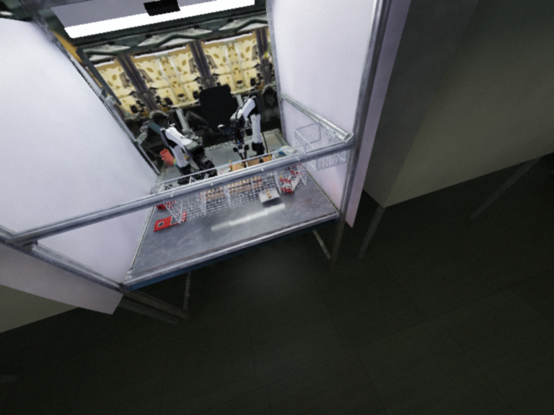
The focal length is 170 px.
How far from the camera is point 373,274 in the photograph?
4.510 ft

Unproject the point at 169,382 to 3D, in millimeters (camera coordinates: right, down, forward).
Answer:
(-705, 1155, 1092)

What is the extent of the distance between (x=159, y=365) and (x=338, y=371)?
121.6cm

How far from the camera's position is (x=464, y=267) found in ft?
4.303

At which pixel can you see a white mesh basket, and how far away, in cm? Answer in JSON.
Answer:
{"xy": [332, 134], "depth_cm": 76.0}

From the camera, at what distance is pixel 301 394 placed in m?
0.976

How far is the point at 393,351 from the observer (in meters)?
1.046

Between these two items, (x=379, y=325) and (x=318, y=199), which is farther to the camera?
(x=379, y=325)

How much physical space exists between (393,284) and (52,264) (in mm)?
1911

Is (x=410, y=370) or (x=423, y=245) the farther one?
(x=423, y=245)

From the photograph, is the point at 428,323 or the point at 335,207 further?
the point at 428,323

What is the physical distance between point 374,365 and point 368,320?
23.7 centimetres

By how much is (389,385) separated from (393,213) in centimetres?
138.5

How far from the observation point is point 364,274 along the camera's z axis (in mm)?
1380

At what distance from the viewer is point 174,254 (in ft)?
2.845

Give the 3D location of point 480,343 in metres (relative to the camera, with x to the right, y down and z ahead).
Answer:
(1.243, 0.832, 1.016)

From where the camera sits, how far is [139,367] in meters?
1.168

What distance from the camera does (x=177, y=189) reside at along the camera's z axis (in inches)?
22.59
